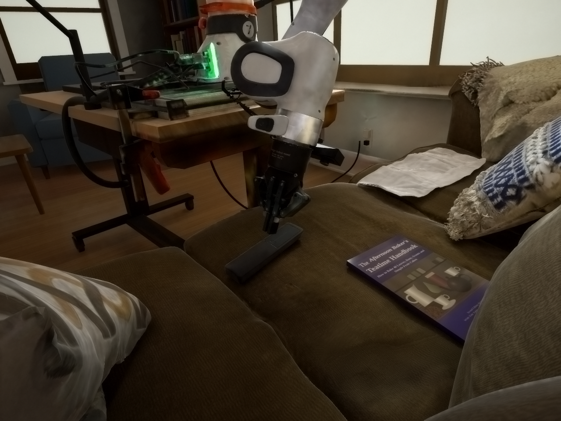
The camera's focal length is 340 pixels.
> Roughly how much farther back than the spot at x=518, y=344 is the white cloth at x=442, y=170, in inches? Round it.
About 29 in.
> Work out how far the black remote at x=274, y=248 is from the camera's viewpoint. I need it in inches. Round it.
About 26 in.
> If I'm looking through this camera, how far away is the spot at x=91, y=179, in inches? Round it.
About 44 in.
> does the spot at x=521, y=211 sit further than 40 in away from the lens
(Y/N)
N.
